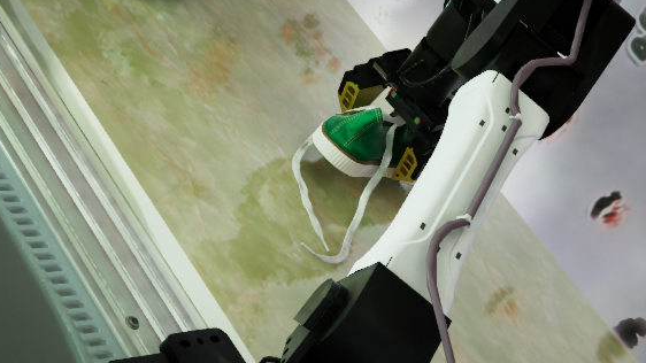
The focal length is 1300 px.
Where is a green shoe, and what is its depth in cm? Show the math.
Pixel: (337, 134)
Edges: (332, 165), (382, 115)
Apparent size = √((382 - 332)² + (165 - 115)²) = 71 px
Physical size ≈ 7.1 cm
Depth = focal length · physical size / apparent size = 1300 · 7.1 / 71 = 130.0 cm
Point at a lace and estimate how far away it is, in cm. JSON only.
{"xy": [351, 229], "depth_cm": 129.5}
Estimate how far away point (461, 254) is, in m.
0.905
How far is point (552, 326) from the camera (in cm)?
146.5
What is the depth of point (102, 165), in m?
1.113
